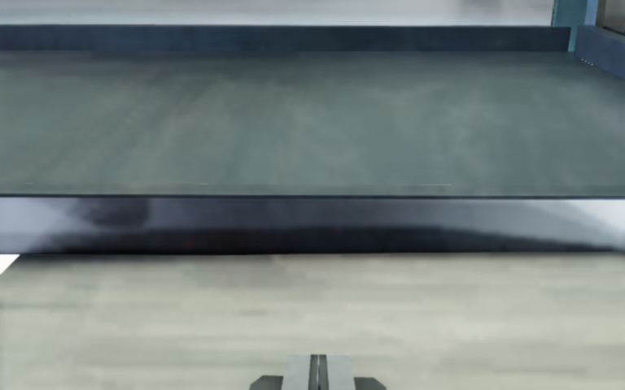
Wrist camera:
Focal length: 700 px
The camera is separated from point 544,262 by 23.8 cm.
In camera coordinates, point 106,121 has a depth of 35.8 cm.
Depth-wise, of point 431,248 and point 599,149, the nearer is point 431,248.
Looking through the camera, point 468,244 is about 24.4 cm away.
